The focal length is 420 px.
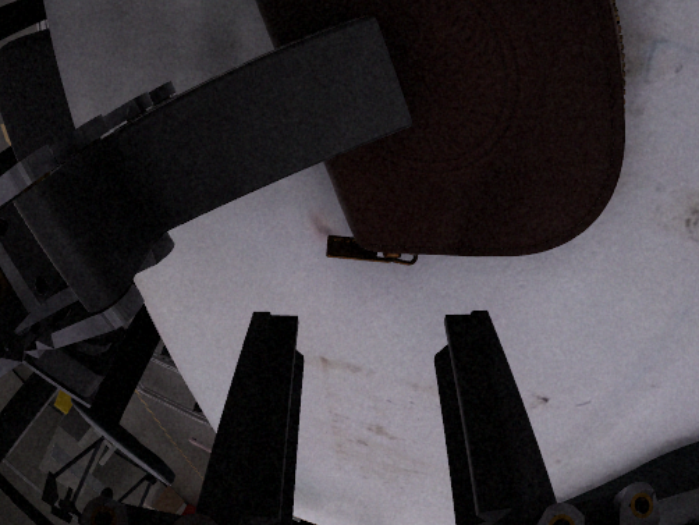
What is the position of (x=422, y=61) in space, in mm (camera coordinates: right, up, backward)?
(16, 45, -85)

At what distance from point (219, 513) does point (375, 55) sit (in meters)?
0.092

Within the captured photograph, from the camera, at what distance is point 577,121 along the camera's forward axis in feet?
0.268

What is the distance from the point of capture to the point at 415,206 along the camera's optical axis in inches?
4.44

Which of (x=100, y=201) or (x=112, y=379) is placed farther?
(x=112, y=379)

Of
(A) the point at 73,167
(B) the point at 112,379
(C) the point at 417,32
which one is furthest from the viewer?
(B) the point at 112,379

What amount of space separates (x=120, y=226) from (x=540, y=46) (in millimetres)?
92

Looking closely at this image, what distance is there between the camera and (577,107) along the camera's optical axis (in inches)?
3.14

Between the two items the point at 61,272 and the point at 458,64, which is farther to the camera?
the point at 458,64

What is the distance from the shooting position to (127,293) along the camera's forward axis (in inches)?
2.60

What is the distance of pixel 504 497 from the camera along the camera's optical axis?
0.072 m

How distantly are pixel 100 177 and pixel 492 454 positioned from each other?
0.314 feet

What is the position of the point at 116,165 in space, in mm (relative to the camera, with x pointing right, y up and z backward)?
(-46, 19, -72)

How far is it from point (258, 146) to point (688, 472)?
0.267 meters

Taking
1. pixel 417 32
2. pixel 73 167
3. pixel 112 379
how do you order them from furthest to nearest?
pixel 112 379
pixel 417 32
pixel 73 167

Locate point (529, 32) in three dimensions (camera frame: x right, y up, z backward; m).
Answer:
(0.038, 0.048, -0.073)

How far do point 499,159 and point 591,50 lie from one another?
35mm

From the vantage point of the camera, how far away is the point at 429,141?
98 millimetres

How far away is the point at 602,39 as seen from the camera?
6.9 cm

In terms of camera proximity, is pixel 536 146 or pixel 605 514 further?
pixel 536 146

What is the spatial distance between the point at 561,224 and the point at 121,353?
0.707 m

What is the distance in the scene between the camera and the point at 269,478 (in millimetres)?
77

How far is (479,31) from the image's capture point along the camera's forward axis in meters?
0.077
